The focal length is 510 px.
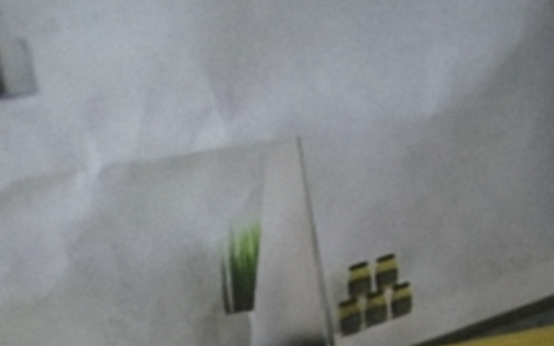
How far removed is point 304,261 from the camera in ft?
0.49

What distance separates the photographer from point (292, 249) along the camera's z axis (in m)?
0.16

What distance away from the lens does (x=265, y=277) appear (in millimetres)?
148

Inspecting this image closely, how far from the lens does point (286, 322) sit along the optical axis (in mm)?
123

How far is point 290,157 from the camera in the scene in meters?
0.26

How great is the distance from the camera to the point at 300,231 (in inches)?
6.73

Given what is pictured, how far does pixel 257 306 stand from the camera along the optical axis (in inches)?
5.30

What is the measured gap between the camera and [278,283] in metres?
0.14
